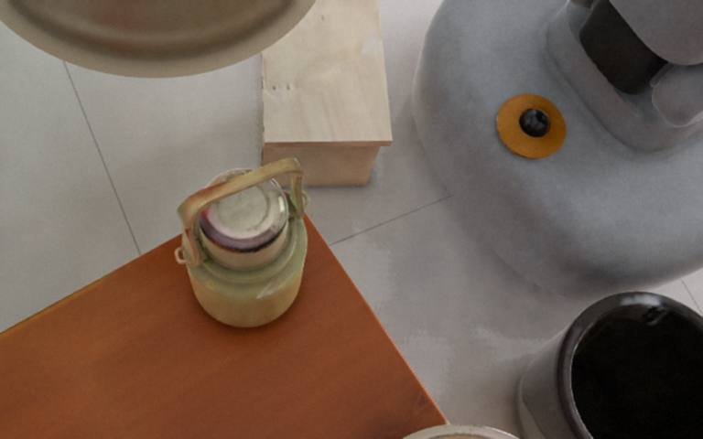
I'd like the distance from the camera to the pale green flask near (226, 297).
=> 630 millimetres
What's the depth of the point at (592, 427) in this frame?
=> 1169 millimetres
Using depth, how far is the pale green flask near (226, 297) from the point at (676, 380)?
=> 708 millimetres
How far off is the point at (241, 263) from whoever took this picture?
=> 599 millimetres
Would the point at (214, 190) be farther from the viewpoint than the point at (323, 11)? Write 1 for yes and 0 for no.
=> 0
Less than 1800 millimetres between the lens and the point at (676, 380)? Write 1 for yes and 0 for no.
=> 1
Estimate the camera's range to the point at (526, 410).
=> 1116 millimetres
